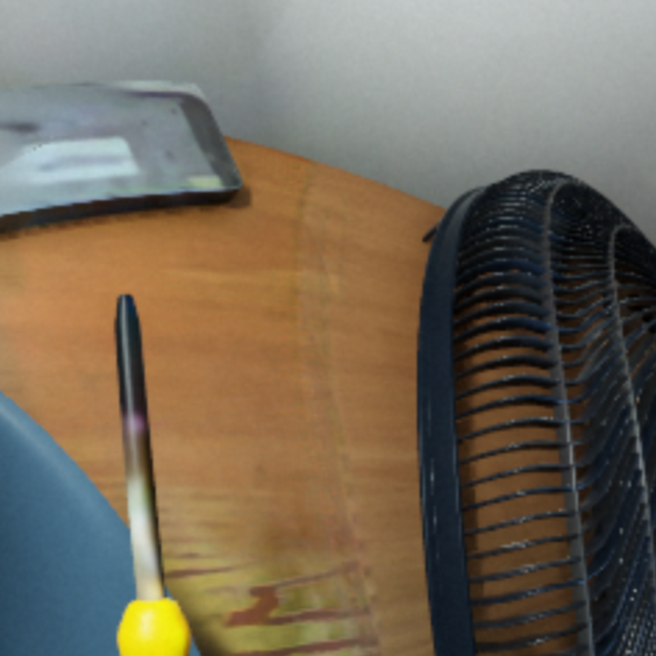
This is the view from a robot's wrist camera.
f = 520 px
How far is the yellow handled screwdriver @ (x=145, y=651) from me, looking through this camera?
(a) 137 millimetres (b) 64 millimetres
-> b
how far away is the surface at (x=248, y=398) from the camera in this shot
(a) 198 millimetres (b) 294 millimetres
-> a
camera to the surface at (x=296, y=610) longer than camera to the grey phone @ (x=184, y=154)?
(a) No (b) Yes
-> a
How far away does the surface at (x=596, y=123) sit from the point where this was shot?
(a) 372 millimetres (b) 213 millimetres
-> a
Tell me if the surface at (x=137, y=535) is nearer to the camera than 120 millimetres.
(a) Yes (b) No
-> a
